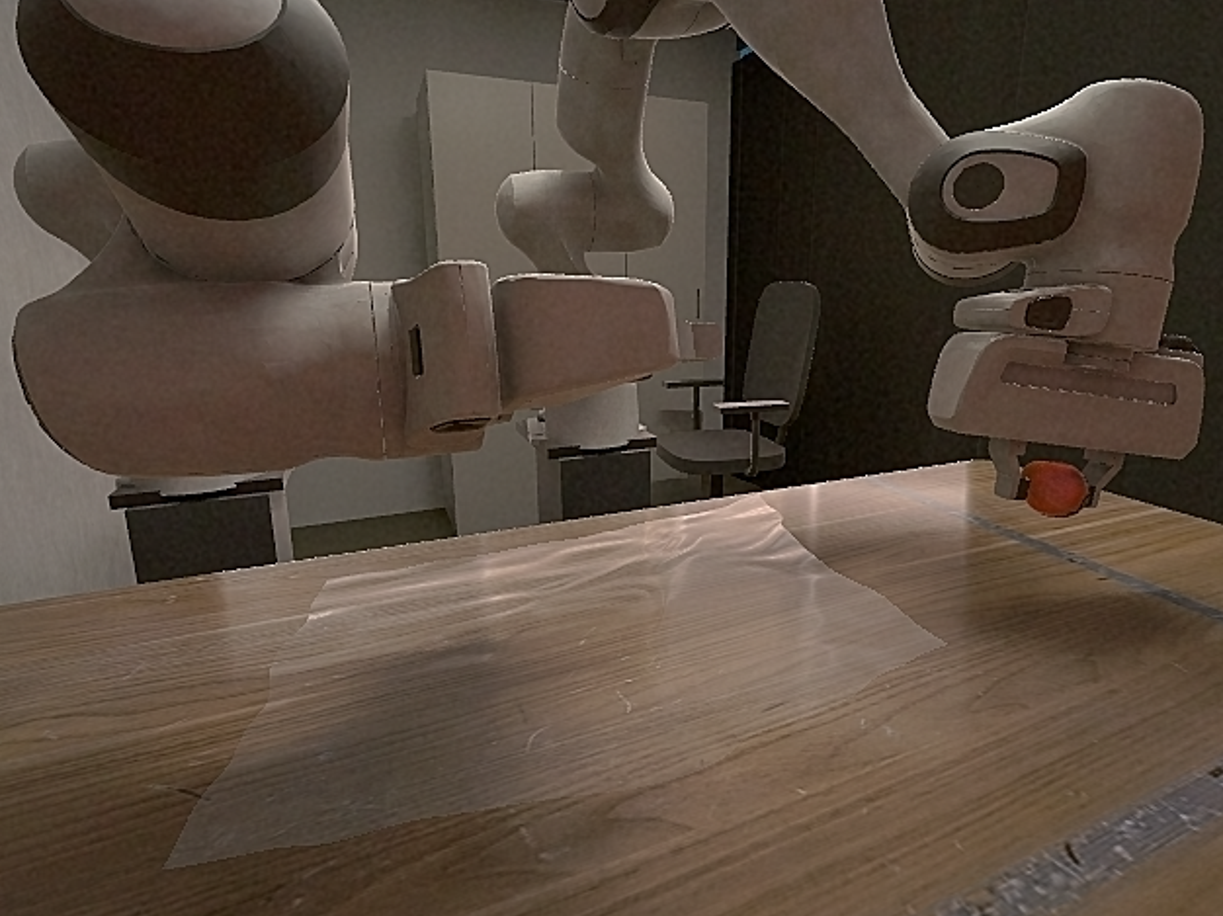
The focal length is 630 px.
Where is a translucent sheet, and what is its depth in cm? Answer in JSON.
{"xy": [608, 698], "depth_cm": 36.9}
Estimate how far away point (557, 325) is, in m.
0.251
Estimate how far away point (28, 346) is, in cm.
23.5
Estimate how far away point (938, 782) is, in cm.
30.9
